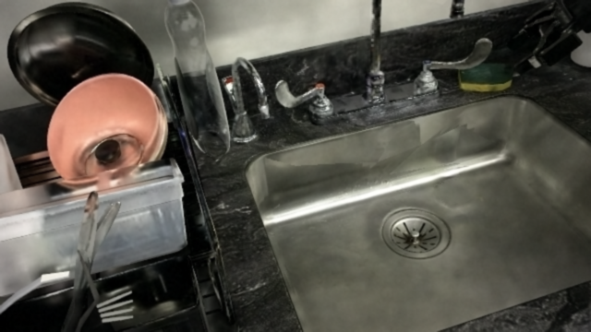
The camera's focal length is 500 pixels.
> Please report the distance between the lens and the pink bowl near (71, 141).
[a] 24.3 inches
[b] 35.5 inches
[a] 24.3 inches
> How much distance separates the camera from the green yellow sponge near (478, 77)?
[a] 202.9 inches
[b] 36.3 inches
[c] 114.3 inches
[d] 64.4 inches
[b] 36.3 inches
> Measure the pink bowl near (71, 141) to the small faucet near (244, 136), straight line.
[a] 7.1 inches
[b] 11.7 inches
[c] 32.0 inches
[d] 19.3 inches
[b] 11.7 inches
> If I'm looking through this camera, how far away is the clear plastic bottle near (205, 111)?
[a] 29.9 inches
[b] 60.8 inches
[a] 29.9 inches
> How far from the camera would you say the sink basket strainer near (416, 234) is?
[a] 34.0 inches
[b] 53.2 inches
[c] 21.7 inches
[a] 34.0 inches
> How much distance separates the camera from the grey utensil near (86, 227)?
[a] 10.2 inches
[b] 14.3 inches
[c] 28.2 inches
[d] 20.1 inches
[b] 14.3 inches
